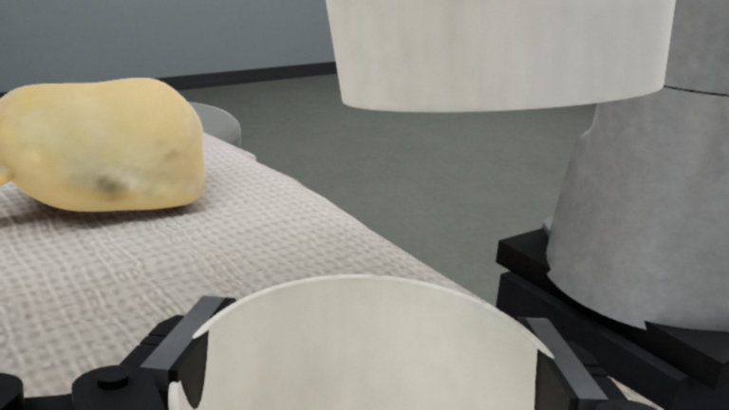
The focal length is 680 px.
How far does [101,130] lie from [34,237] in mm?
92

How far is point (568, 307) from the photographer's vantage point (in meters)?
0.44

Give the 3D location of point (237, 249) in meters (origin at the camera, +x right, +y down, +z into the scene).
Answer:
(-0.092, 0.032, 0.493)

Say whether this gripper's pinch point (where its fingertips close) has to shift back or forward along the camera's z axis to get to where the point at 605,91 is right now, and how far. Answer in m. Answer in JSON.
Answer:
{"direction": "back", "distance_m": 0.060}

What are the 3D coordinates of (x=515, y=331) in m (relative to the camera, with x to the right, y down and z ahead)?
(0.030, 0.026, 0.136)

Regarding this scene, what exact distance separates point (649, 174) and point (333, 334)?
0.958 feet

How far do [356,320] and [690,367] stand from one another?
300 millimetres

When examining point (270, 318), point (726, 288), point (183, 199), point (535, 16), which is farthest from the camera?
point (183, 199)

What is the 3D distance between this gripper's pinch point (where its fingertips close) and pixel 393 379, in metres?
0.01

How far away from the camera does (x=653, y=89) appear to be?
0.10m

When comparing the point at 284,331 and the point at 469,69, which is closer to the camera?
the point at 469,69

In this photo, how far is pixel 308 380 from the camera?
15.6 centimetres

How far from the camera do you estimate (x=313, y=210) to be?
565 millimetres

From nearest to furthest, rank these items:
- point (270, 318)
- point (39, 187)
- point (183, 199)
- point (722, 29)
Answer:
point (270, 318)
point (722, 29)
point (39, 187)
point (183, 199)

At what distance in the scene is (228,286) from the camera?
44.5cm

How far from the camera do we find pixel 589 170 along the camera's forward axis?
0.43m

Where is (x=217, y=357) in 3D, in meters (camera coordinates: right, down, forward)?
(-0.029, 0.030, 0.134)

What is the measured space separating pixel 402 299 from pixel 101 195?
0.41 m

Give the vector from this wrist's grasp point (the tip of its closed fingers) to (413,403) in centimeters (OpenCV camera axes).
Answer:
(1.0, 1.5, 0.7)

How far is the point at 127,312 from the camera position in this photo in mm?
410

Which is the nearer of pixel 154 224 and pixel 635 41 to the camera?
pixel 635 41

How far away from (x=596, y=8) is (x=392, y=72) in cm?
2.8

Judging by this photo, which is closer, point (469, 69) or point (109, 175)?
point (469, 69)

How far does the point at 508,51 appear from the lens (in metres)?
0.09

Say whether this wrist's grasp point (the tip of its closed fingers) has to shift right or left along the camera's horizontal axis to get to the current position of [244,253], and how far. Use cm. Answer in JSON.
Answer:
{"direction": "left", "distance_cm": 8.8}

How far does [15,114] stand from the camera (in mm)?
488

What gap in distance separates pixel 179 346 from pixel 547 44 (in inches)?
3.19
